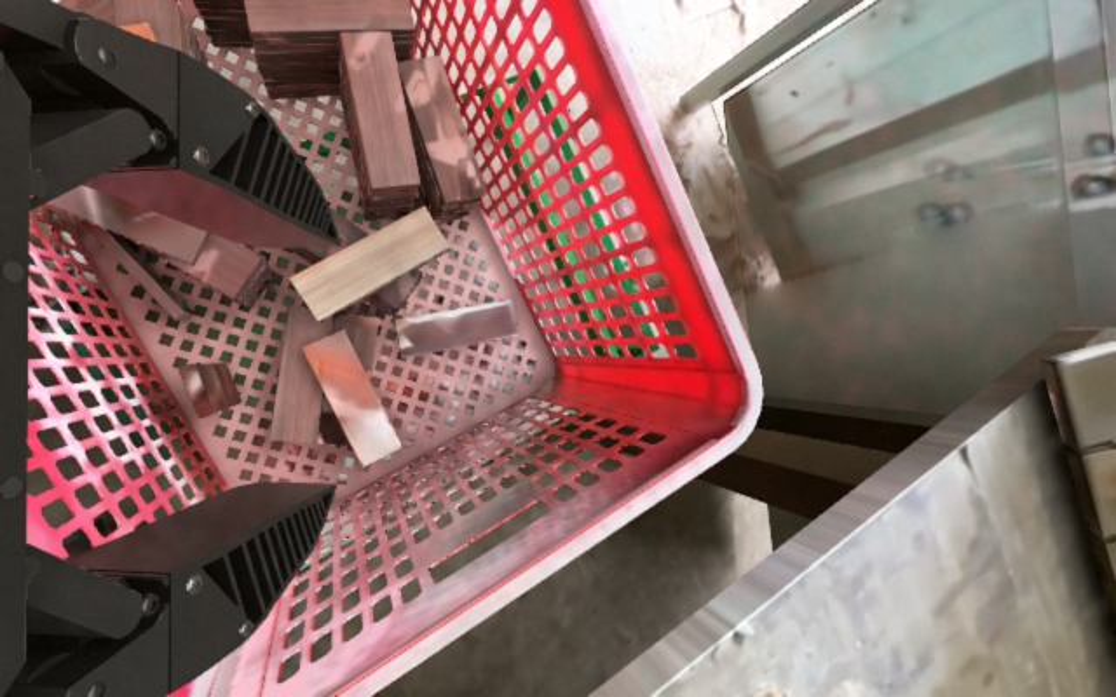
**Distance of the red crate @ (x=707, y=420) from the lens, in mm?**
It's 431 millimetres away.

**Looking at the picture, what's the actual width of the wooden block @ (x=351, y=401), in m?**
That'd be about 0.05 metres.

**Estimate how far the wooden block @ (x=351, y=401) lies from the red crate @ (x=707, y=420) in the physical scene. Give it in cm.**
I'd say 40 centimetres.

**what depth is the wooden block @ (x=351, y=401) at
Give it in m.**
Depth: 0.64 metres.

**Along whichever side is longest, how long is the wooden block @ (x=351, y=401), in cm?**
Estimated 15 centimetres.

